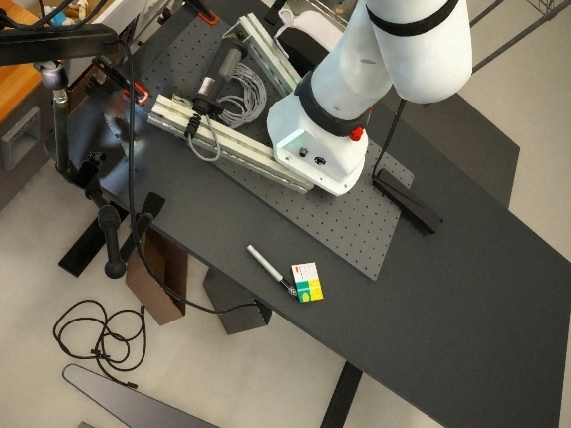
How far are the coiled grey cable at (249, 116) and the felt pen at (288, 288) from each other, in centimetres? Just the number.
34.4
How far are the dark gray cylinder at (207, 94) and the point at (196, 291) from each other, in centimetres? Just the number.
84.1
How far are the point at (59, 287) and the point at (164, 352) from each other, in centimetres? Just the number.
37.2
How far are the point at (197, 135) and the point at (343, 268) from each other, in centimetres? Just the number.
38.7
How far are the point at (352, 280) and the point at (412, 286) from each other, in centimetres? Just the number.
15.7
